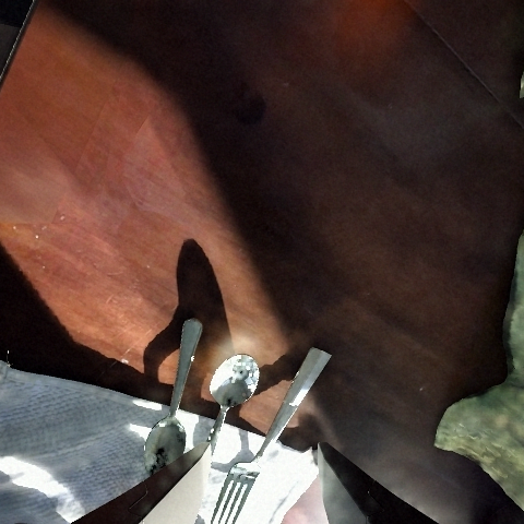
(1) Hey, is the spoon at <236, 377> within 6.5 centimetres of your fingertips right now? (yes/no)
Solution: No.
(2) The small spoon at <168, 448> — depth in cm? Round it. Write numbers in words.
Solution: Twenty-three centimetres.
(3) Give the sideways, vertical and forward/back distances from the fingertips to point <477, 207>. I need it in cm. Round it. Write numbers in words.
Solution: Fifteen centimetres right, eleven centimetres up and nine centimetres forward.
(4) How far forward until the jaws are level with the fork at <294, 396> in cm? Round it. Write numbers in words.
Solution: Ten centimetres.
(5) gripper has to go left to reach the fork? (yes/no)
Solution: No.
